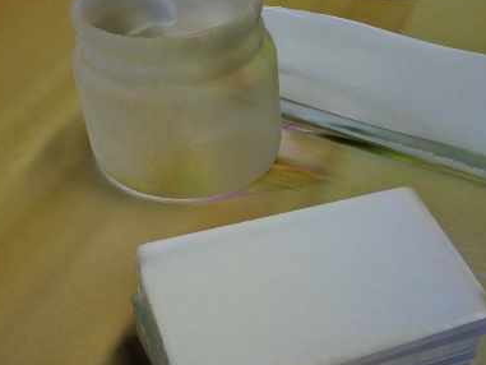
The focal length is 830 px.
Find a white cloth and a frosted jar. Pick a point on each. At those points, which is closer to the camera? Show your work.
White cloth: at (424, 89), depth: about 23.2 cm
Frosted jar: at (179, 65), depth: about 19.7 cm
Depths: 19.7 < 23.2
Answer: frosted jar
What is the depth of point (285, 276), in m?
0.163
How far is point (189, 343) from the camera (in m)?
0.151
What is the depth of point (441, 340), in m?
0.151
